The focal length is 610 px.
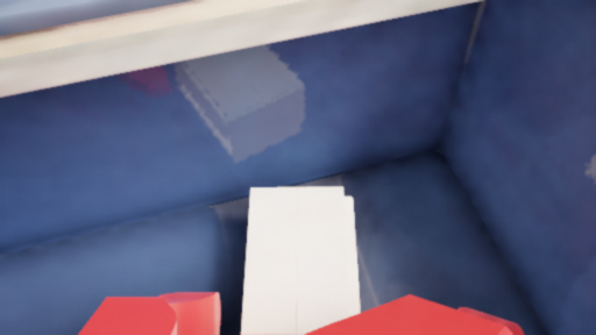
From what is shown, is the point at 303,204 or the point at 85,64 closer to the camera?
the point at 85,64

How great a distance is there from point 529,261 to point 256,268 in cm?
5.4

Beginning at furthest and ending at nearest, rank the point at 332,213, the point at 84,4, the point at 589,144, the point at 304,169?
the point at 304,169 → the point at 332,213 → the point at 589,144 → the point at 84,4

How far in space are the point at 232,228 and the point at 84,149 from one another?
0.04 meters

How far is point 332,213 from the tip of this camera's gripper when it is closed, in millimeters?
20

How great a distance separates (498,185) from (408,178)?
2.4cm

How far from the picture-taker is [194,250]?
13.1cm

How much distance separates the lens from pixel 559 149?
0.338ft

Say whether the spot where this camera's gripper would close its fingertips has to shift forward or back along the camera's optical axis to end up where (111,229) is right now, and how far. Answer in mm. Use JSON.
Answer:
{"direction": "forward", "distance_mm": 22}

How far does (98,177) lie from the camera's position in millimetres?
122

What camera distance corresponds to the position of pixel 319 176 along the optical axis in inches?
5.62

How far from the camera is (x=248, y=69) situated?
0.11 m

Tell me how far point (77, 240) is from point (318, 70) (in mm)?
65

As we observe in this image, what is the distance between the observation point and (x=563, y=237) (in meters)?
0.11

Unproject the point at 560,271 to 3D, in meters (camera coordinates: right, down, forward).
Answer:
(0.048, 0.019, 0.110)

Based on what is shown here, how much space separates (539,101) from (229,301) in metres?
0.07

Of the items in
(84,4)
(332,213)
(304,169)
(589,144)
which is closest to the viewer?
(84,4)

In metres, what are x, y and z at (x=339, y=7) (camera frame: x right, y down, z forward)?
(0.005, -0.018, 0.070)

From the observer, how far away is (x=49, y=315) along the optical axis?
4.81 inches

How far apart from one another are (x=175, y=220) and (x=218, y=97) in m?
0.04

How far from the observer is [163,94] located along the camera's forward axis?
111mm

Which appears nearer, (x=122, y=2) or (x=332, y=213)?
(x=122, y=2)

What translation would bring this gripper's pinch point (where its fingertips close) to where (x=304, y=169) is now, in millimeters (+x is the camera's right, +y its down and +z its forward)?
(2, -26, 27)

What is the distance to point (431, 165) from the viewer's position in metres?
0.14

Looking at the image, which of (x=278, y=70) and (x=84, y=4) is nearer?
(x=84, y=4)

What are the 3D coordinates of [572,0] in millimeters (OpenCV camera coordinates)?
(42, -25, 92)

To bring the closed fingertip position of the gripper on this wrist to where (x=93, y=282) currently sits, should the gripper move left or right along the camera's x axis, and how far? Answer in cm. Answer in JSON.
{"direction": "left", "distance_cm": 4.2}
